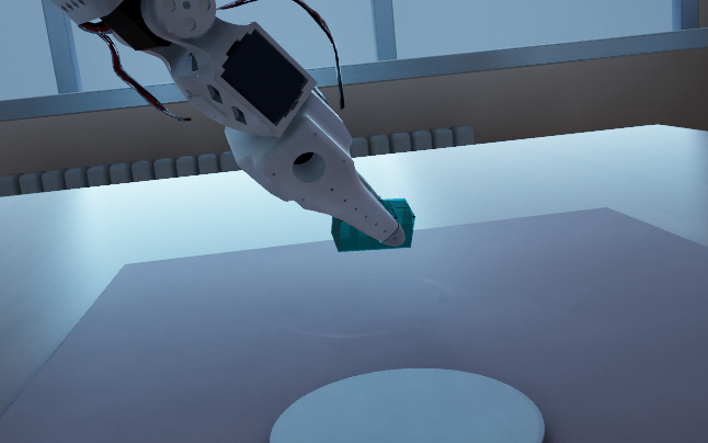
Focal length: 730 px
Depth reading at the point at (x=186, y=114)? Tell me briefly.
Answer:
Relative to the camera, the point at (x=186, y=114) sits at a depth of 188.6 centimetres.
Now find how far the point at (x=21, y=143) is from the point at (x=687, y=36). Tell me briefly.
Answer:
Going straight from the point at (x=687, y=36) to the point at (x=21, y=143) covers 170.9 centimetres.
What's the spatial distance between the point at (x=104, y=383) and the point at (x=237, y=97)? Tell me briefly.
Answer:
distance from the point at (x=104, y=383) to the point at (x=237, y=97) is roughly 13.3 centimetres
